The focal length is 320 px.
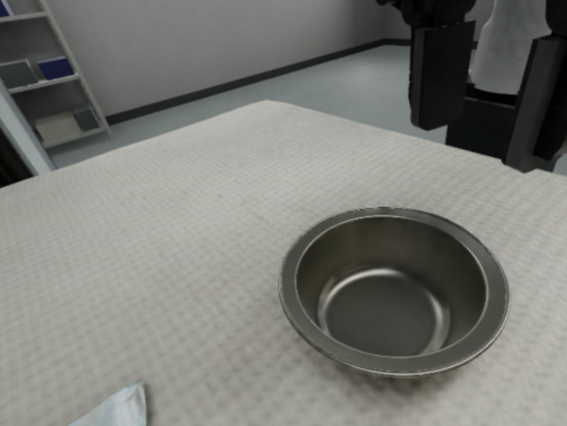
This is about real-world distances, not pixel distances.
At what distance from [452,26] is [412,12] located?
1.6 cm

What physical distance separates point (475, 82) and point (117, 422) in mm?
616

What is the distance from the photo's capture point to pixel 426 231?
0.21 m

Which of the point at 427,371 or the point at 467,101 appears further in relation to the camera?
the point at 467,101

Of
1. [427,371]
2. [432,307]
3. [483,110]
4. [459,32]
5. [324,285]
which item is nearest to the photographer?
[459,32]

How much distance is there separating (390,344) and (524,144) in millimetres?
146

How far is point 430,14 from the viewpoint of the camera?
10.6 centimetres

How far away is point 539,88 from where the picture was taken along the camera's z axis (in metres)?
0.08

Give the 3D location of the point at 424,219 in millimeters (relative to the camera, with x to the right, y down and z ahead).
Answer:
(101, 5, 215)

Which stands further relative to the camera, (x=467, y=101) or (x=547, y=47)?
(x=467, y=101)

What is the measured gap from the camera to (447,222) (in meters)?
0.21

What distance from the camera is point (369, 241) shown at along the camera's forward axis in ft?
0.77

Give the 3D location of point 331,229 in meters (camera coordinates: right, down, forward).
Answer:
(0.036, 0.012, 0.227)

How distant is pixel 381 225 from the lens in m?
0.23

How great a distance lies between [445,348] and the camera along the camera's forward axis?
140 mm

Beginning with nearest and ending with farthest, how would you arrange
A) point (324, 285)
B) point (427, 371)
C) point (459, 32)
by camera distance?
point (459, 32) → point (427, 371) → point (324, 285)

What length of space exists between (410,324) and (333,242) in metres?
0.07

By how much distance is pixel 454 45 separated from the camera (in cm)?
11.2

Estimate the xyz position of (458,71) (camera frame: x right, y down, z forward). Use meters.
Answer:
(0.069, -0.055, 0.118)

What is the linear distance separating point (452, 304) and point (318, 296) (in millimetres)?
87

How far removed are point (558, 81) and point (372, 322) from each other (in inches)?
6.61

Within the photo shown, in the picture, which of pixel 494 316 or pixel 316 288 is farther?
pixel 316 288

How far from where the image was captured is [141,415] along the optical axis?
7.17 inches
